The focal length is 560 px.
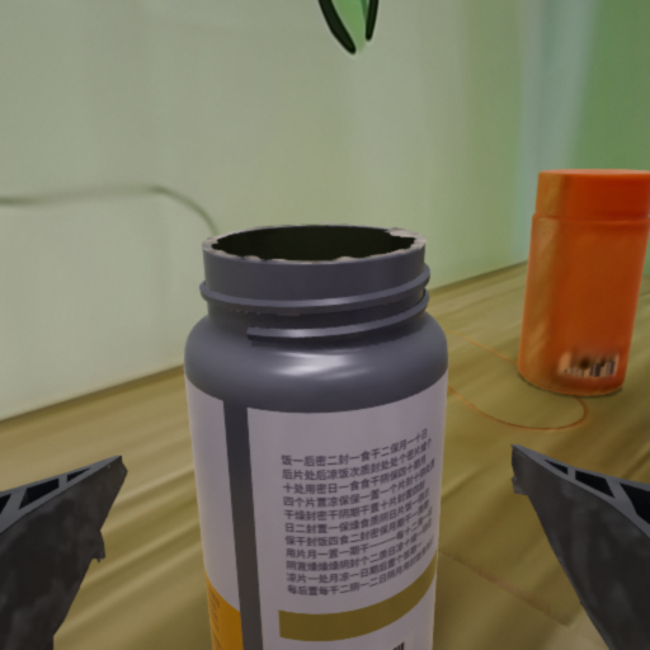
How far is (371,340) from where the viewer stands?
91 mm

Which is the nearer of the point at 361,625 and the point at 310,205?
the point at 361,625

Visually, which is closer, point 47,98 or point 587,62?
point 47,98

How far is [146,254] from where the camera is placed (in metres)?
0.29

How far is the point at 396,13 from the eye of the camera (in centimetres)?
37.2

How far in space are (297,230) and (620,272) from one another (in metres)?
0.19

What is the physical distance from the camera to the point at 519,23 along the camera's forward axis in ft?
1.57

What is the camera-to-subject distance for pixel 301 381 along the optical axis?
0.09 m

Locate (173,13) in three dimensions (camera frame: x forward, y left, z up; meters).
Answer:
(0.270, 0.074, 0.151)

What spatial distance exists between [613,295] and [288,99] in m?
0.21

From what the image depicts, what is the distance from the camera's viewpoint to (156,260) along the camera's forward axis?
0.30 m

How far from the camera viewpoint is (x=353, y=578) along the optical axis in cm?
9.8

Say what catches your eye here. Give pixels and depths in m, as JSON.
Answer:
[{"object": "orange bottle", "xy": [601, 262], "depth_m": 0.253}]

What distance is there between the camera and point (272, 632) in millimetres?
103

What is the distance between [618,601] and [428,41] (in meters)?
0.41

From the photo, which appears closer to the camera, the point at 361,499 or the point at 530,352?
the point at 361,499

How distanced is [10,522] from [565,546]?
8.8 centimetres

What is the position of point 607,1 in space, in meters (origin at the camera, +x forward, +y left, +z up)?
(0.470, -0.239, 0.273)
